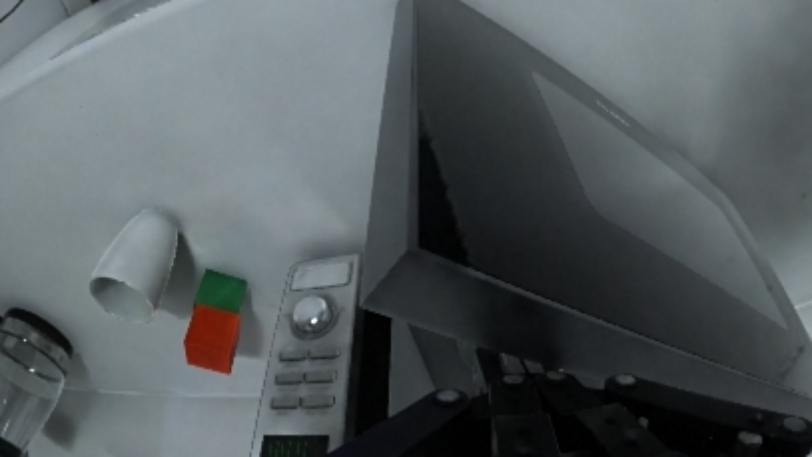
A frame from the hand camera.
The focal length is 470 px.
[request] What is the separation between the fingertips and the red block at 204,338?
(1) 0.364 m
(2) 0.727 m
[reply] (1)
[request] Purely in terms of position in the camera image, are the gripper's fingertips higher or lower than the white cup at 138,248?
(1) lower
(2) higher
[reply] (1)
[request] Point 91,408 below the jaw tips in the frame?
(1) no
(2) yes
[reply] (2)
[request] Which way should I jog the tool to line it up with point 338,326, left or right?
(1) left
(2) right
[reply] (1)
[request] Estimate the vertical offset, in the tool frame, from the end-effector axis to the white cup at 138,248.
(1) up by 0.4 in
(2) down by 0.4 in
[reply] (2)
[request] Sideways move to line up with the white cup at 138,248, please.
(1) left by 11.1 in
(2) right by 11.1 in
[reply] (1)
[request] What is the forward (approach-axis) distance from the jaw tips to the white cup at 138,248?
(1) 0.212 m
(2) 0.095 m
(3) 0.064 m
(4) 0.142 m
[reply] (1)
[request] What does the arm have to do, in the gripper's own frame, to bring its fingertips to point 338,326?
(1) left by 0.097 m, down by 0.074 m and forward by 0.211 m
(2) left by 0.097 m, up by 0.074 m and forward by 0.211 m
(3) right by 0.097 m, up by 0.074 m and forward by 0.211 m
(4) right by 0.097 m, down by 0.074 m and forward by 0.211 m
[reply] (1)
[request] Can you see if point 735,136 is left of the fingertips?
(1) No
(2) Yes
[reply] (1)
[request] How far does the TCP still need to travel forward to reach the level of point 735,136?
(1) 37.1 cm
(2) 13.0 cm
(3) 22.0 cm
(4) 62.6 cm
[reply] (3)
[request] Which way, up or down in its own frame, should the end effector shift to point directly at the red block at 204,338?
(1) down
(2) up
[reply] (1)
